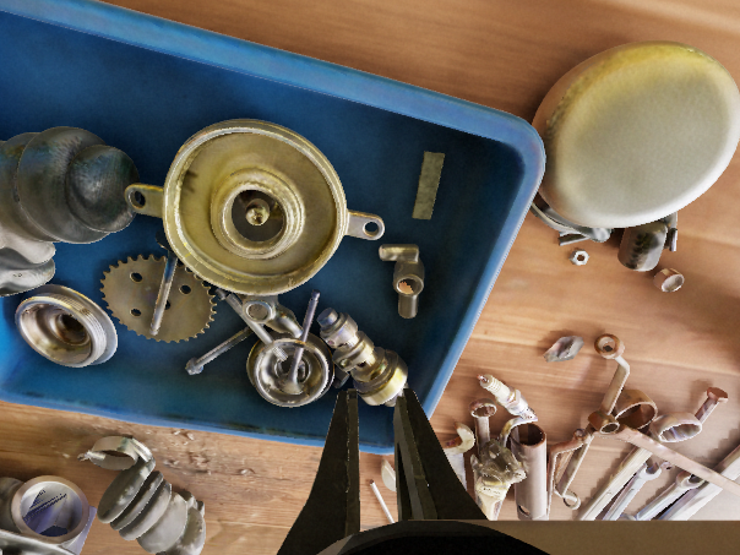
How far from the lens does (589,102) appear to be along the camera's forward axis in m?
0.139

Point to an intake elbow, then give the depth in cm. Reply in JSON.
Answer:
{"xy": [131, 502], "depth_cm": 25.1}

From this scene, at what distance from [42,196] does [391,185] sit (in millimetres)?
132

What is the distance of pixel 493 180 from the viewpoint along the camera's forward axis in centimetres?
16.0

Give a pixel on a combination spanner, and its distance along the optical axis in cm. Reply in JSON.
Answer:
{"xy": [630, 460], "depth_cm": 29.1}

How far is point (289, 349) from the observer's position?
213mm

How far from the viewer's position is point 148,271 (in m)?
0.185

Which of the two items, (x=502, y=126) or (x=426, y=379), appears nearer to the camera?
(x=502, y=126)

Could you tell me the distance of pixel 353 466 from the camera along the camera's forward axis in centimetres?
8.5

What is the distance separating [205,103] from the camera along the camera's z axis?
15.1 centimetres

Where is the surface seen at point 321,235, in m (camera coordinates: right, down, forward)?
(-0.022, -0.018, 0.165)

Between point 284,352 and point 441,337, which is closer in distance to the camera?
point 441,337

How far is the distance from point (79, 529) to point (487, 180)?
0.353m

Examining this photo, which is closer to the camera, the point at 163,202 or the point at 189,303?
the point at 163,202

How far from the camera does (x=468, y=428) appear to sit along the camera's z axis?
26.3 centimetres

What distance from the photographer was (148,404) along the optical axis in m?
0.203

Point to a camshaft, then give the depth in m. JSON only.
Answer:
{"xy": [375, 369], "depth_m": 0.199}

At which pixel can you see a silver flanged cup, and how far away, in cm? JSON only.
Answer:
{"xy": [76, 343], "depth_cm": 19.9}

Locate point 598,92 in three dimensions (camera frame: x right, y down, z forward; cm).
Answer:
(7.9, -6.4, 13.7)

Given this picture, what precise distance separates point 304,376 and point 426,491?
0.483 ft

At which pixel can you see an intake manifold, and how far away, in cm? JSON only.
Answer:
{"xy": [80, 183], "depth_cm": 13.0}

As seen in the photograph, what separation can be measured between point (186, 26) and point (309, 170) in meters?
0.060
